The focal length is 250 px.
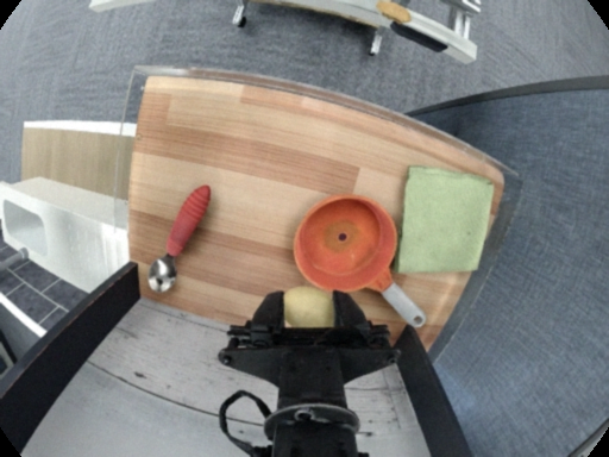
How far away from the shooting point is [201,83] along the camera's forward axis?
18.3 centimetres

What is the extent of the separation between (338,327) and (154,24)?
1.114m

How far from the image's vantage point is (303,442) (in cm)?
6.4

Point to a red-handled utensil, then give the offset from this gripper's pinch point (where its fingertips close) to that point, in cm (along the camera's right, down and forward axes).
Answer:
[187,212], offset (-10.6, -6.9, 2.0)

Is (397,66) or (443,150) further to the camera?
(397,66)

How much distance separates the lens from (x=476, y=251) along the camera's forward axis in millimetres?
222

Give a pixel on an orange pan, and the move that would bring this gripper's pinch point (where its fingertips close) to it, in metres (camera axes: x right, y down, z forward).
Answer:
(326, 251), offset (0.017, -0.034, 0.047)

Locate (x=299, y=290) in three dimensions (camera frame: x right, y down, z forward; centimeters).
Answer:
(-0.4, 4.3, 16.8)

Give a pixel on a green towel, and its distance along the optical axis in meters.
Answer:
[456,232], 0.214 meters

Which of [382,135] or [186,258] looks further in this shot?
[186,258]

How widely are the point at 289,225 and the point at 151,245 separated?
5.87 inches

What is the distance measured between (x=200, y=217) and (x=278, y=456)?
0.193 metres

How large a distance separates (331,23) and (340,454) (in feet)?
3.133

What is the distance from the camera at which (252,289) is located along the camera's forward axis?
0.246m

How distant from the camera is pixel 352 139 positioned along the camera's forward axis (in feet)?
0.662

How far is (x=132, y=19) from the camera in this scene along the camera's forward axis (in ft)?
1.891

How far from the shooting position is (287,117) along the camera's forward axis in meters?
0.195

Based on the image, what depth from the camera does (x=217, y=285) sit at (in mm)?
244

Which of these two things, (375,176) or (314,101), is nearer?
(314,101)

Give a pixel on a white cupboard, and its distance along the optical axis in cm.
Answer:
(112,129), 29.3 cm

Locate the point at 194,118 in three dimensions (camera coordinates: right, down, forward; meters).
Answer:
(-0.098, -0.098, 0.193)
